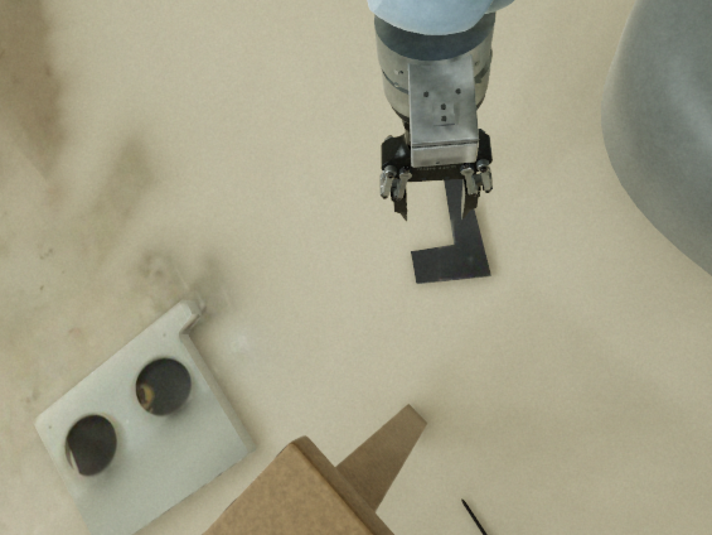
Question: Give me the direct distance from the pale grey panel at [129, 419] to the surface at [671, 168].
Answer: 74.1 cm

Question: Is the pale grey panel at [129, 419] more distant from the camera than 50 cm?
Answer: Yes

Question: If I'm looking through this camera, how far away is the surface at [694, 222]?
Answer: 52.0 cm

